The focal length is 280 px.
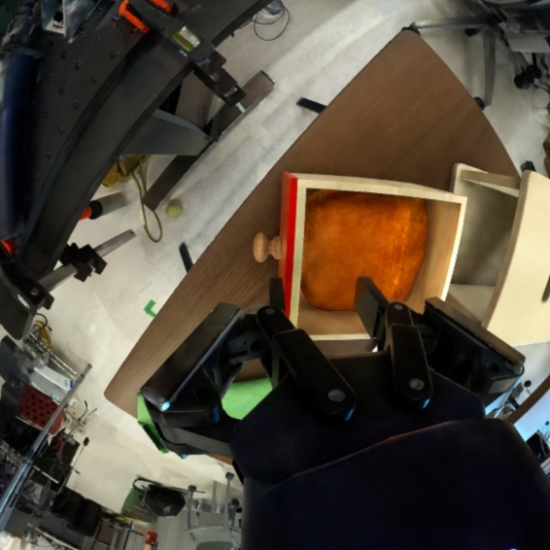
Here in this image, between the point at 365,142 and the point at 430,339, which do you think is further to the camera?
the point at 365,142

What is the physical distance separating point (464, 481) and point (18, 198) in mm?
307

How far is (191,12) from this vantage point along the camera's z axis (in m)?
0.140

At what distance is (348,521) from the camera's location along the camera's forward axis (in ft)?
0.094

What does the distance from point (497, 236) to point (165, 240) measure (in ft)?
3.241

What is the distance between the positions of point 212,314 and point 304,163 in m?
0.177

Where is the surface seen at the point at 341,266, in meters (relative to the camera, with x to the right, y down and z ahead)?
(0.050, -0.006, 0.204)

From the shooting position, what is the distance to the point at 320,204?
195 mm

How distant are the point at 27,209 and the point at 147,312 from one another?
99.4cm

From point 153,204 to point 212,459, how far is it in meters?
1.673

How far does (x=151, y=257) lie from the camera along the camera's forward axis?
1.002 metres

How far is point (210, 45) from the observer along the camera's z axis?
0.120 meters

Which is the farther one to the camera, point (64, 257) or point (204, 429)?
point (64, 257)

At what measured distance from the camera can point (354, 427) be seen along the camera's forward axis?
67 millimetres

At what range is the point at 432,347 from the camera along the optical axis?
0.121m

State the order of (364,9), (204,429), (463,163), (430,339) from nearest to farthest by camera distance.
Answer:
(204,429) < (430,339) < (463,163) < (364,9)

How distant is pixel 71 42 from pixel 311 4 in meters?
0.943

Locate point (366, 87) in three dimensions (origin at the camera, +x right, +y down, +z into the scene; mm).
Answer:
(86, -169, 205)

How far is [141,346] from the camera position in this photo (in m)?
0.312

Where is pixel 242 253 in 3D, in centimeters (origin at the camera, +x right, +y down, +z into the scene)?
(-3.1, -2.1, 26.7)

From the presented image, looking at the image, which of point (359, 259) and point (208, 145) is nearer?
point (359, 259)

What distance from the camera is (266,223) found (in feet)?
0.838

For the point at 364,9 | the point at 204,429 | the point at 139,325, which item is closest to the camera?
the point at 204,429
